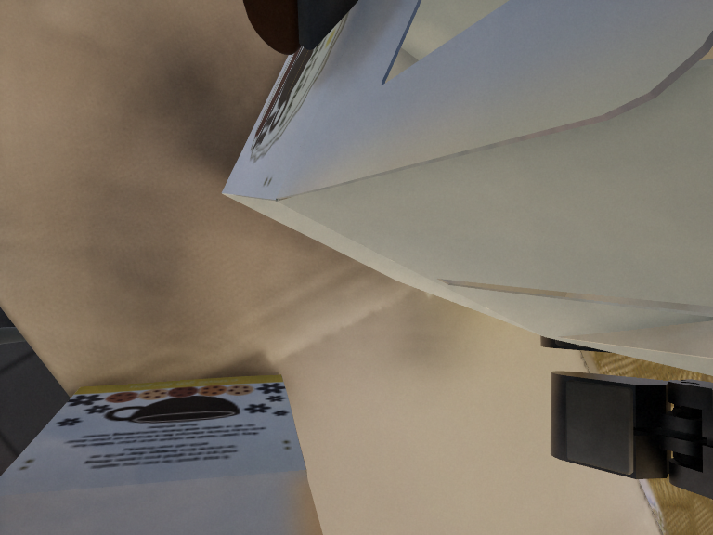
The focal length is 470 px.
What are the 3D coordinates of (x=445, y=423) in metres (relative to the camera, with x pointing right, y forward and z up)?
(0.056, 0.302, -0.099)

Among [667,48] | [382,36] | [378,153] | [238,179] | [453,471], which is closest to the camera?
[667,48]

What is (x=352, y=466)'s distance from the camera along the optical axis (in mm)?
288

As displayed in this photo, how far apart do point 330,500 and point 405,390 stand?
79 mm

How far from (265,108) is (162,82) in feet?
0.26

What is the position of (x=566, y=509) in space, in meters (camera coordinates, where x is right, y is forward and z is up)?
(0.148, 0.333, -0.170)

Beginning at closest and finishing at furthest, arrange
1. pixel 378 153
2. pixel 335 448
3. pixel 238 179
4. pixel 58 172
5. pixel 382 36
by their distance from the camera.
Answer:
pixel 378 153 → pixel 382 36 → pixel 238 179 → pixel 58 172 → pixel 335 448

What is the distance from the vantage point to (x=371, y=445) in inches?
11.41

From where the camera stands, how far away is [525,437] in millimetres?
319

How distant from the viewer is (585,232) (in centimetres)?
6.2

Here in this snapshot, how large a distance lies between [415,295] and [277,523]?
173 millimetres

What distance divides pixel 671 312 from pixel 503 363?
0.24 metres

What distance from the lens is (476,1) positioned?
0.564 feet

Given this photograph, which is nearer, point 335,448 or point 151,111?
point 151,111

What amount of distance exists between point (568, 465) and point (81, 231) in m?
0.34

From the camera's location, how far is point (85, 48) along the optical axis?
0.23 meters

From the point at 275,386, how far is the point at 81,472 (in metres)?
0.10

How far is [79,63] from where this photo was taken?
231mm

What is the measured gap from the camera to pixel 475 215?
0.07 meters

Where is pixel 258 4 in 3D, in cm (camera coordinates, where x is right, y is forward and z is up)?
(-2.3, 11.0, 6.1)

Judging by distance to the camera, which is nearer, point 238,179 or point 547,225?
point 547,225

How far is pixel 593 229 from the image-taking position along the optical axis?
6.0cm

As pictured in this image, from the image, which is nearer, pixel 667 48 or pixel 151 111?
pixel 667 48
